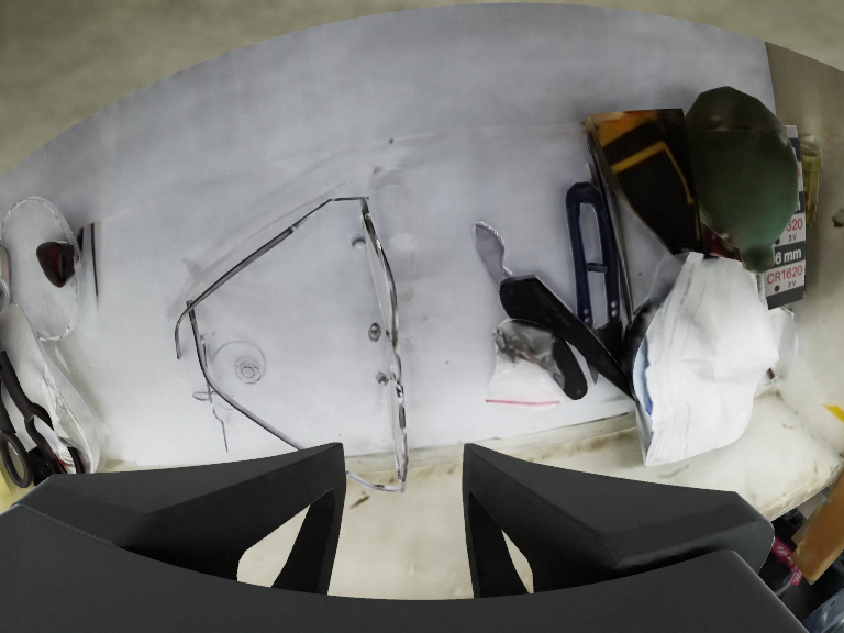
left or right to line up w/ the black shears?
left
Given the gripper's current pointing direction, how far ahead of the fingertips is the long thin rod, in m? Digits only.
0.067
what's the in-plane offset to the long thin rod from the tool tip's line
(Unit: m) Digits only. Count right and down as positive.
(0.085, -0.076)
Tell me whether the spot at pixel (723, 482) sits left of the fingers.
Nope
